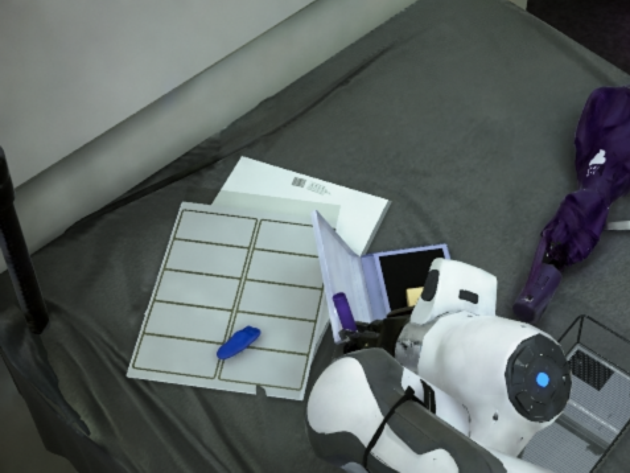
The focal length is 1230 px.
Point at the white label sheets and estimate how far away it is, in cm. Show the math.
Location: (252, 250)
Opposite edges: (158, 275), (322, 309)
Size in pixels = √((322 − 158)² + (309 − 275)²) = 167 px
True size ≈ 21.7 cm
Depth = focal length × true size ÷ size in pixels = 1230 × 21.7 ÷ 167 = 159.8 cm
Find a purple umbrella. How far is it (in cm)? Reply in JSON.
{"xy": [614, 149], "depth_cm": 166.7}
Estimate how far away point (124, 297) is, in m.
1.56
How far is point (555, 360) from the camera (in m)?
0.99
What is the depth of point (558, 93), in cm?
182.5
